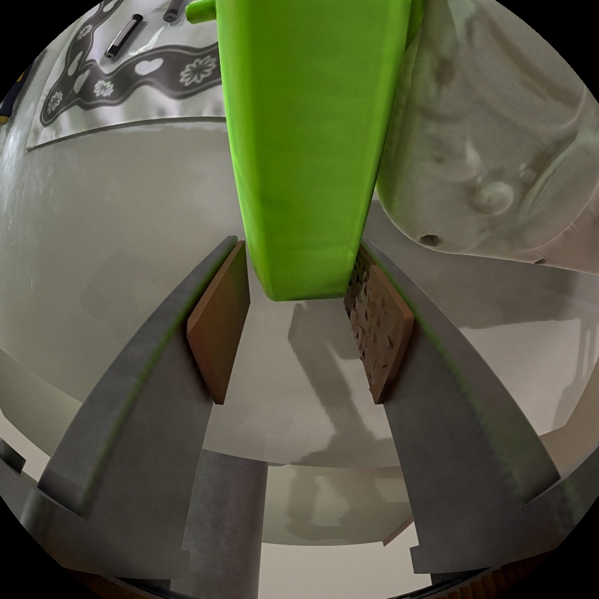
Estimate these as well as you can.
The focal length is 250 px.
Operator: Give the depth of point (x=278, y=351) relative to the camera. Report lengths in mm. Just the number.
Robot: 135
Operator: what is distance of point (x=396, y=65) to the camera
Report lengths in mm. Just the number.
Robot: 21
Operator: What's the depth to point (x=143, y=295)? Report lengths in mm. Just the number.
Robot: 125
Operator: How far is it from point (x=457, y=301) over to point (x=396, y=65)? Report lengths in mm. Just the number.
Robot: 142
